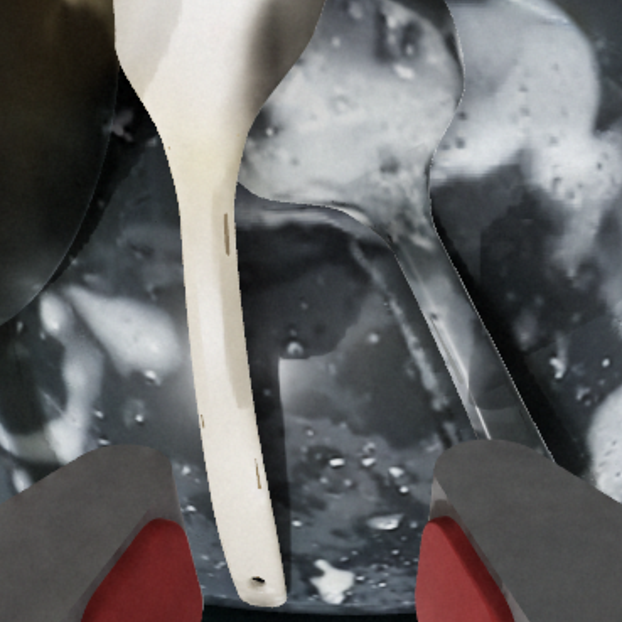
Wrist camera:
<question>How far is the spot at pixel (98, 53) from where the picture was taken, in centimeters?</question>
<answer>10.2 cm</answer>
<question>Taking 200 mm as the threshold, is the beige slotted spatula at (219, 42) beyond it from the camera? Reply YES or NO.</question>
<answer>NO</answer>
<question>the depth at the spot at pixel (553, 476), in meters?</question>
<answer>0.067 m</answer>
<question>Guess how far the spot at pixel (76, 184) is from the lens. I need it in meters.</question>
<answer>0.113 m</answer>
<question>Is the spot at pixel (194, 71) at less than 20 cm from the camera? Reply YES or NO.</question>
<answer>YES</answer>
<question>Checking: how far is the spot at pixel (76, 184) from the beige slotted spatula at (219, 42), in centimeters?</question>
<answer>5.2 cm</answer>
